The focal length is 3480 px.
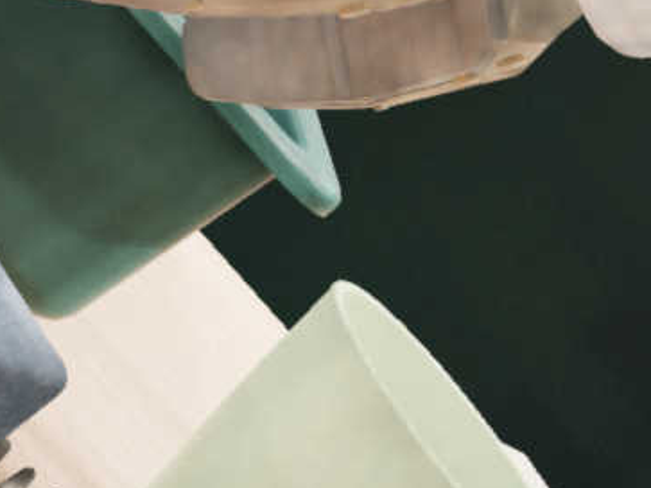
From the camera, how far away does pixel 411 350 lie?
74.7cm

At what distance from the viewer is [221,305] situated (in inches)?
39.90

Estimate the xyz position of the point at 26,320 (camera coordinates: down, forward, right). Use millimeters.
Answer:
(15, 701, -60)

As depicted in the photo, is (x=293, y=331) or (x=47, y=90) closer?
(x=293, y=331)

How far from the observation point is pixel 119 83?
2.549 feet

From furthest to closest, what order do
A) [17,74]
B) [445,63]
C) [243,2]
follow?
[17,74], [445,63], [243,2]

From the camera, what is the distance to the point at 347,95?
708 mm

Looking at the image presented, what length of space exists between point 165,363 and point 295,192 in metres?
0.139

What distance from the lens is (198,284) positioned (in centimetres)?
100.6

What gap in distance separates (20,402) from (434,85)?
4.09 inches

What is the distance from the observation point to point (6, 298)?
2.294ft

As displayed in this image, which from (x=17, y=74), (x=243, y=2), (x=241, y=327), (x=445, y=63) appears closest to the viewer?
(x=243, y=2)

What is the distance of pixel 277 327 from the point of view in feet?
3.485

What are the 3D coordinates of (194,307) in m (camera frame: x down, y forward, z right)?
(0.018, 0.981, -0.037)

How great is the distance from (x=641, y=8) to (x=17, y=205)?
213mm

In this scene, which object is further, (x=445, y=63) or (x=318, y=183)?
(x=318, y=183)

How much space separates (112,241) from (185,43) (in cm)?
7.4

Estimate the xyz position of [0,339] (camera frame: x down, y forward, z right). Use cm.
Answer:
(1.9, 67.8, -6.3)

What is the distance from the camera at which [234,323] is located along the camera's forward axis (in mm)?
1012

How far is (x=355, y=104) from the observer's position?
711 mm

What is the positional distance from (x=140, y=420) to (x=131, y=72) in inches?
4.16

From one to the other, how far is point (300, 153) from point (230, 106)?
0.99 inches

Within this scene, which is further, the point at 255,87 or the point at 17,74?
the point at 17,74
